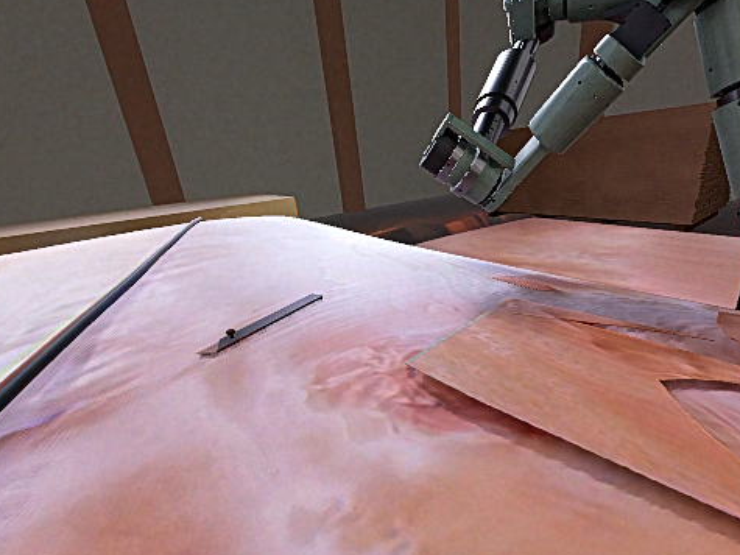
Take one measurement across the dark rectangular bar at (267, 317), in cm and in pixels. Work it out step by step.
Actual size ~ 16.3 cm
Edge pixels: (199, 353), (314, 293)
Size in the image = sqrt((314 - 199)**2 + (353 - 293)**2) = 130 px
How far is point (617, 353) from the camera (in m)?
0.30
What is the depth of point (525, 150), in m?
0.50
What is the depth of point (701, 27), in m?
0.36
